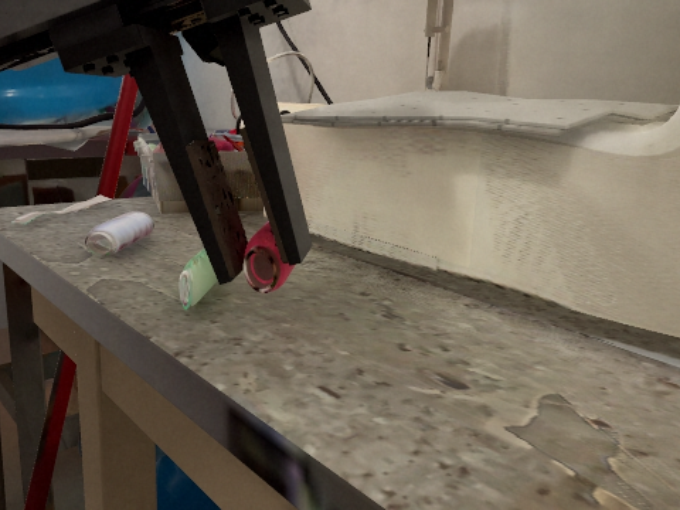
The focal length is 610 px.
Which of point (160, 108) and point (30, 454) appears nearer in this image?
point (160, 108)

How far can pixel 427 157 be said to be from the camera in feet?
0.961

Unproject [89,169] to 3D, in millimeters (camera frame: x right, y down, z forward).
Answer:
(-459, -158, 1102)

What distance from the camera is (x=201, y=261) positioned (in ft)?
0.854

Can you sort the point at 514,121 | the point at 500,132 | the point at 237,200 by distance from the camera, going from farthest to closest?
the point at 237,200 > the point at 500,132 > the point at 514,121

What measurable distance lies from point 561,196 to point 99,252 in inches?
9.26

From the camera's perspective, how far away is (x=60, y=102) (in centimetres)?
80.2

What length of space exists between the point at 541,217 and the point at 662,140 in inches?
2.02

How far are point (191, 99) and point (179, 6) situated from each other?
0.106 feet

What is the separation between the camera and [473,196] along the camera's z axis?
0.901 ft

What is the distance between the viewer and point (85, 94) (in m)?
0.818

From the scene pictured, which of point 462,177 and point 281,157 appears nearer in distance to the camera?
point 281,157

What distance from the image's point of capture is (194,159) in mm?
191

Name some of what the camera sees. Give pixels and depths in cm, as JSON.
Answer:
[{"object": "red rod", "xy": [41, 472], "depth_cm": 68.4}, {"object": "white thread spool", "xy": [114, 240], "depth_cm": 32.8}]

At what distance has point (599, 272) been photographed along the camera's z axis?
0.239 meters

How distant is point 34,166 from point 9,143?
1.099 ft

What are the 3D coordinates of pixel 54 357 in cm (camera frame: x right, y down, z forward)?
(-53.3, 19.2, 111.8)

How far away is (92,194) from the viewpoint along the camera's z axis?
86.1cm
